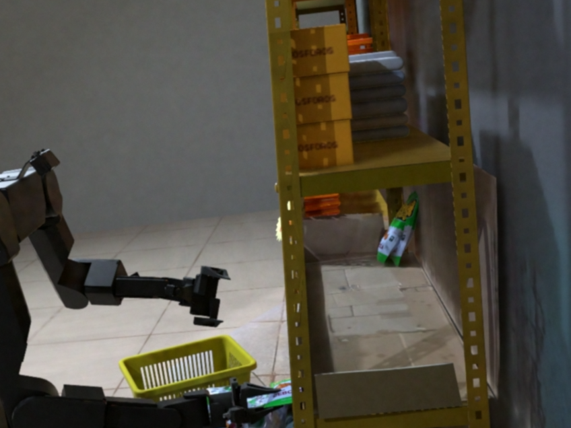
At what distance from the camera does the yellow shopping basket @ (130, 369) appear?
7.9 feet.
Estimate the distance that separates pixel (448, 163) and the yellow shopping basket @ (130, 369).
5.2 feet.
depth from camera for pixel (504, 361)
3.9 feet.
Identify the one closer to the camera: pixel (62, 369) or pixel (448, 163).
Pixel (448, 163).
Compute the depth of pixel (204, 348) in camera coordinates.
8.2 feet.
